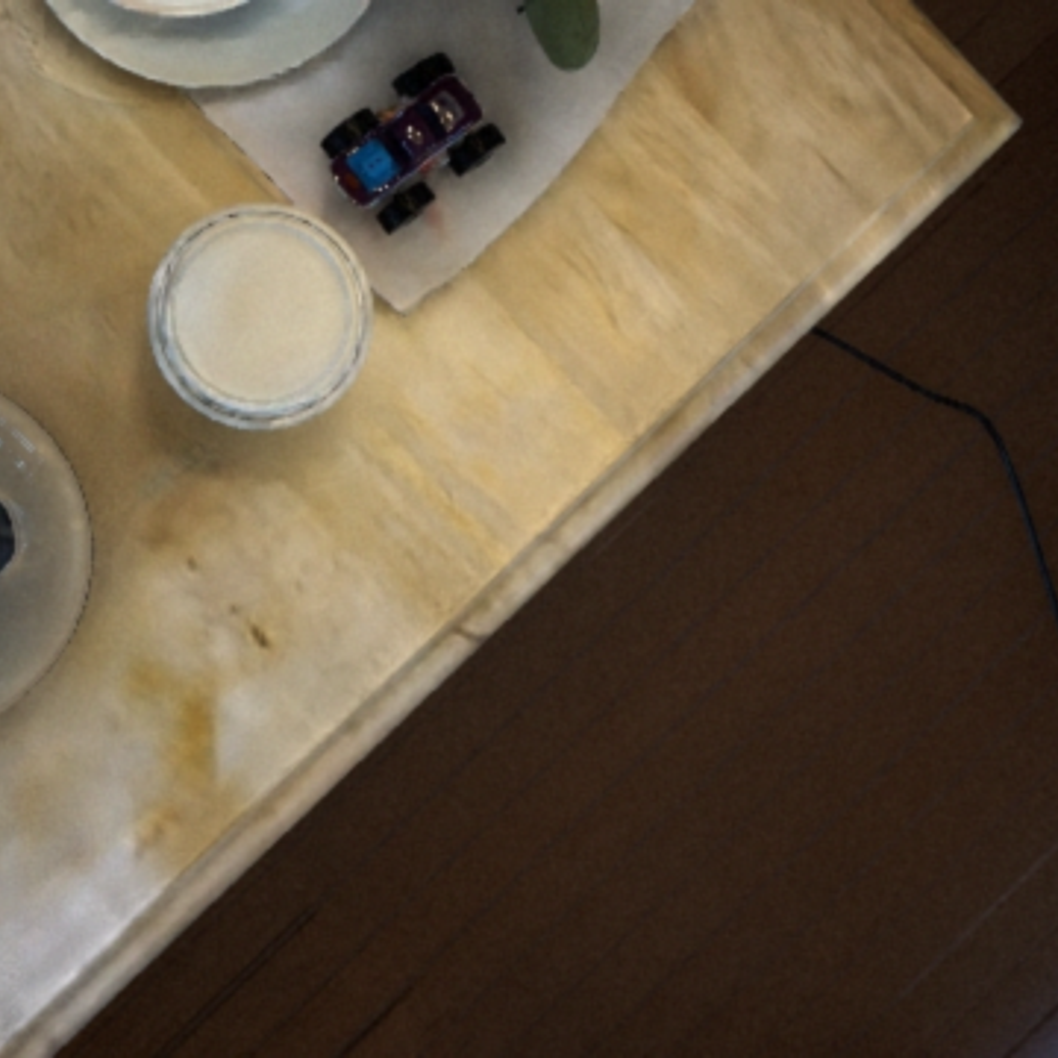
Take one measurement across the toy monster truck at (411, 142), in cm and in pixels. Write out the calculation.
Real size: about 7.1 cm
Opposite edges: (346, 196), (472, 93)
Size in the image = sqrt((472 - 346)^2 + (196 - 93)^2) = 163 px
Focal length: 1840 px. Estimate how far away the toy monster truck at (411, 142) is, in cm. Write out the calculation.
Distance = focal length * real size / size in the image = 1840 * 7.1 / 163 = 80.1 cm
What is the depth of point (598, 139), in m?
0.843
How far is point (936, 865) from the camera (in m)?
1.778
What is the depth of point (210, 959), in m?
1.757
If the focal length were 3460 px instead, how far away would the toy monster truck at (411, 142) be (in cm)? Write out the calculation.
Distance = focal length * real size / size in the image = 3460 * 7.1 / 163 = 150.7 cm
